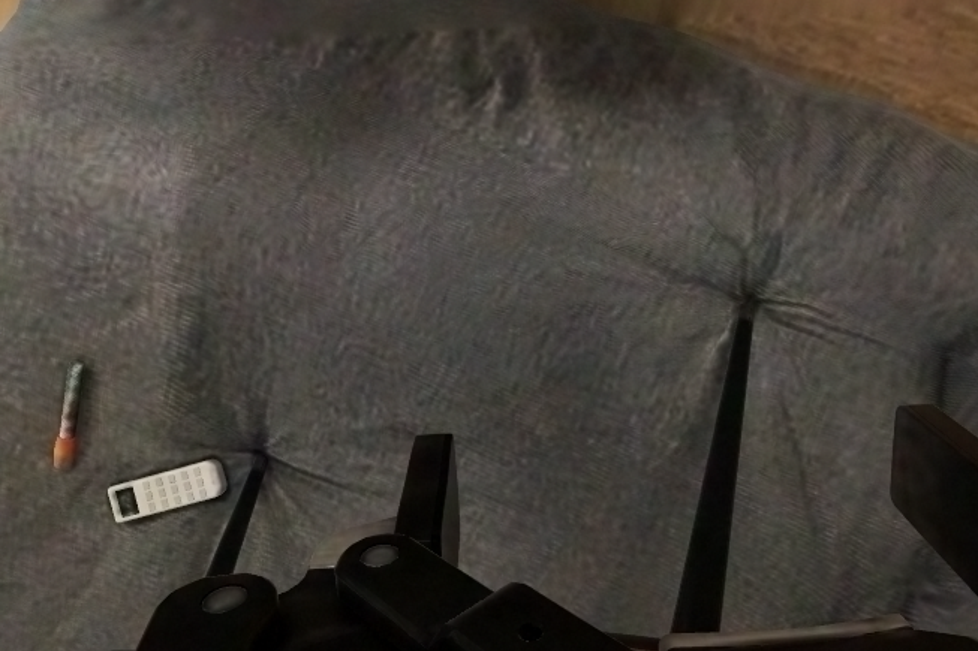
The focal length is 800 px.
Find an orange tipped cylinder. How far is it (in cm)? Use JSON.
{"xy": [74, 395], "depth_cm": 91.7}
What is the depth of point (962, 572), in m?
0.135
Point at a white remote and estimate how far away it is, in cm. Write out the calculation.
Pixel: (175, 490)
Edge pixels: (112, 505), (224, 475)
Span in the image = √((224 − 112)² + (505 − 475)²) = 116 px
Physical span ≈ 13.8 cm
Distance = focal length × physical span / span in the image = 800 × 13.8 / 116 = 95.2 cm
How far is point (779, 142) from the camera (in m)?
0.875
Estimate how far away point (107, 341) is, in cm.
90.5
